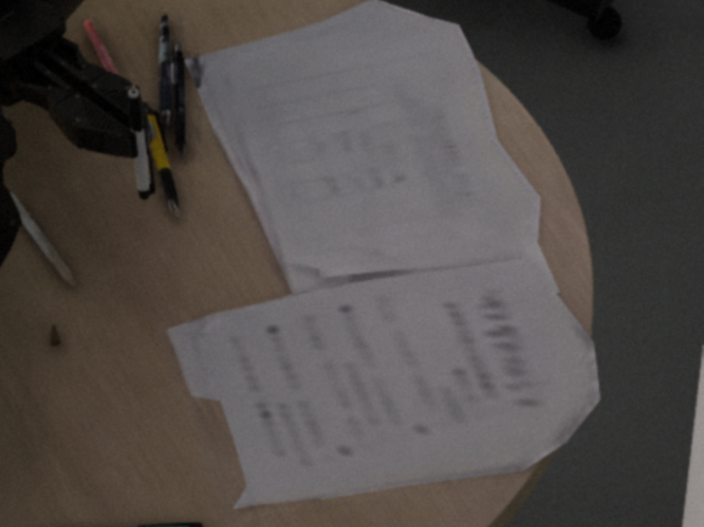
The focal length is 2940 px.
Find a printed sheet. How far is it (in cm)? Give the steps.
Position in the image: (290, 402)
Edge pixels: (222, 407), (594, 354)
Apparent span = √((594 - 222)² + (407 - 354)²) = 376 px
Physical span ≈ 30.9 cm
Depth = focal length · physical span / apparent span = 2940 · 30.9 / 376 = 241.6 cm
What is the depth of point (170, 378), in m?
2.426
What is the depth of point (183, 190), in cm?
257.7
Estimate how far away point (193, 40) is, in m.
2.711
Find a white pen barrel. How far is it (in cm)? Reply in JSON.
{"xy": [142, 194], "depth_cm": 248.0}
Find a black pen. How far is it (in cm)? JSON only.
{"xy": [180, 124], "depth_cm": 262.0}
